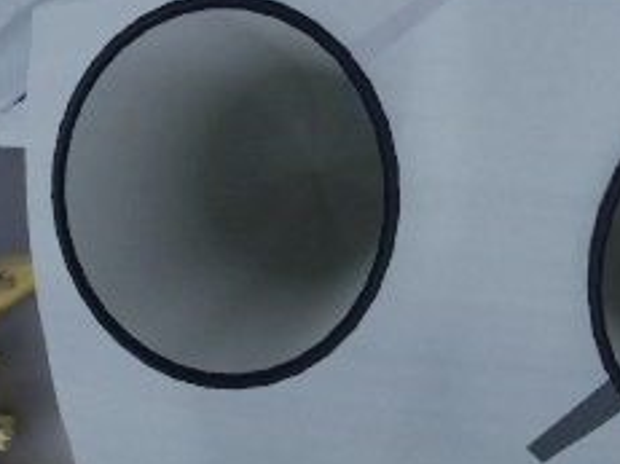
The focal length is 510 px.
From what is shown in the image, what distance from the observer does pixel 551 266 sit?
56 millimetres

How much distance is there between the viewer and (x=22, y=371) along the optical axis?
1.138 ft

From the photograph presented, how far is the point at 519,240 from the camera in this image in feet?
0.185

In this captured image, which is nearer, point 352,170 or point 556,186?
point 556,186

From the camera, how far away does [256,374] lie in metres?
0.067

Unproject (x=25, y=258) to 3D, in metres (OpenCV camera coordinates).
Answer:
(-0.169, 0.009, 0.273)

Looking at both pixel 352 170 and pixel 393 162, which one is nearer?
pixel 393 162

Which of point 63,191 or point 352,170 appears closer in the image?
point 63,191

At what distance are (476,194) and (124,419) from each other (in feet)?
0.217

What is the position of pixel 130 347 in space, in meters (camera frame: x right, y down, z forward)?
(-0.027, 0.016, 0.072)

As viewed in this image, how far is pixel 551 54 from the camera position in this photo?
5.2 centimetres

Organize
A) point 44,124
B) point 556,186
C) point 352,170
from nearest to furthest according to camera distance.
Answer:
point 556,186 → point 44,124 → point 352,170

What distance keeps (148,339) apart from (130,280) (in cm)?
1.2

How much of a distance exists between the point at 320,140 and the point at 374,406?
6.5cm

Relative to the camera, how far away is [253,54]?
8.8cm

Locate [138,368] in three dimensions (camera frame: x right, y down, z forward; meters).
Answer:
(-0.028, 0.020, 0.076)

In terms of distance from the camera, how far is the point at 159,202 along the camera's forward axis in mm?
96

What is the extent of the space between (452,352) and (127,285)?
5.2cm

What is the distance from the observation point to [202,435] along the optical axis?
0.247ft

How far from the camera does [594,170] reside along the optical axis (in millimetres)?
52

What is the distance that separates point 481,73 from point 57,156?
59 millimetres

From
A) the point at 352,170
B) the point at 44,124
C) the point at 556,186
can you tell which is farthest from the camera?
the point at 352,170

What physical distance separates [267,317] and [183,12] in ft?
0.171
